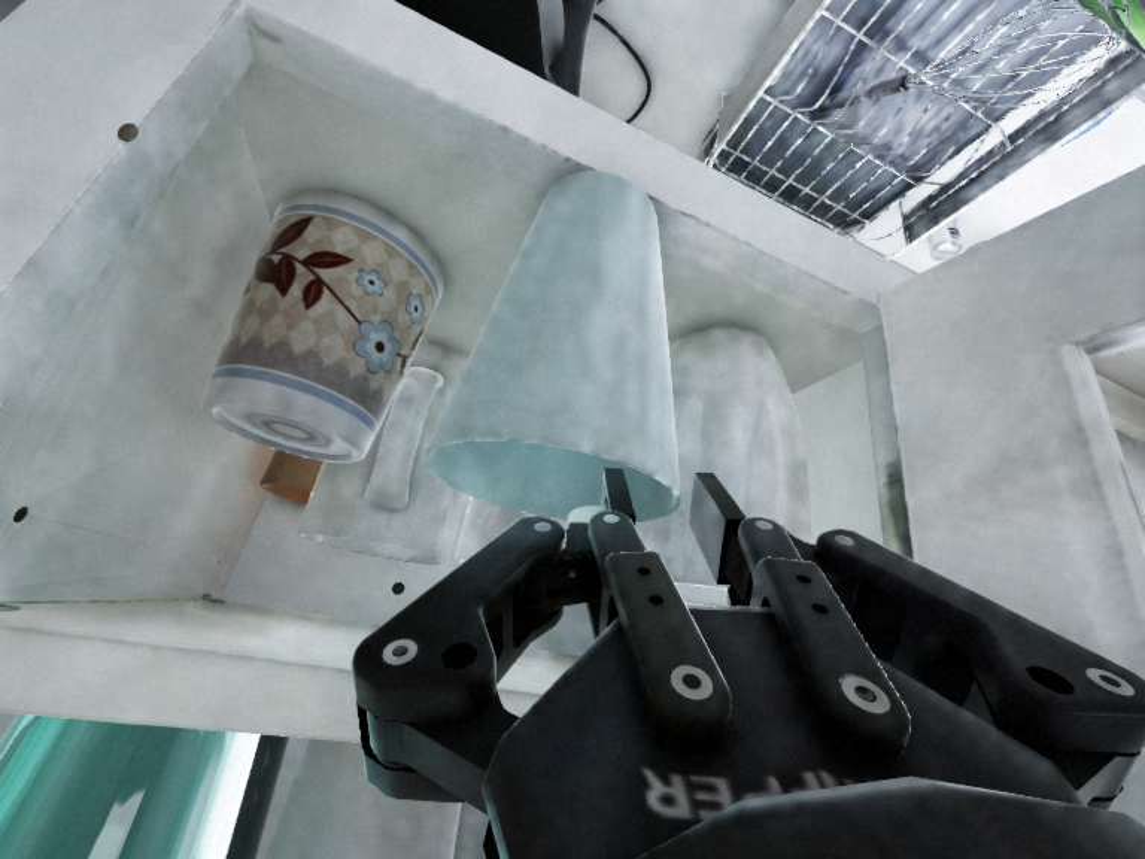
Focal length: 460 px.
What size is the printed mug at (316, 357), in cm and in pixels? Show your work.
Physical size ≈ 13.2 cm
Opposite edges: (280, 450), (376, 208)
Size in pixels = √((376 − 280)² + (450 − 208)²) = 260 px
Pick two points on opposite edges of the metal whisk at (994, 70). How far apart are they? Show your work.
Physical size ≈ 7.2 cm
Opposite edges: (977, 34), (1013, 107)
Size in pixels = √((1013 − 977)² + (107 − 34)²) = 81 px
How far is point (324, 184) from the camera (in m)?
0.220
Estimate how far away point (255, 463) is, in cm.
33.4
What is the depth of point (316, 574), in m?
0.377
